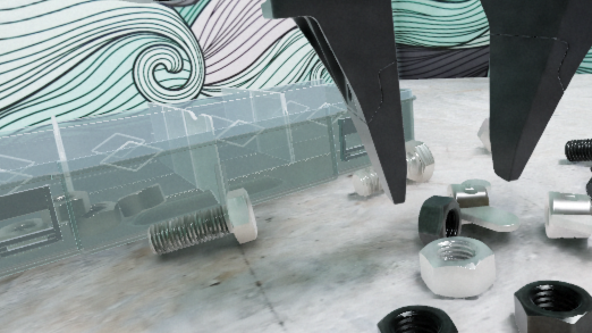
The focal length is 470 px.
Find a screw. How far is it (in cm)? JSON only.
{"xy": [245, 230], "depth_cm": 22.8}
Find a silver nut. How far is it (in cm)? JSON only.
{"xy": [470, 276], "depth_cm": 16.1}
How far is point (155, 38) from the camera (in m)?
0.699
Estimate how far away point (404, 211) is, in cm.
25.0
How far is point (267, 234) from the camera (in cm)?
24.2
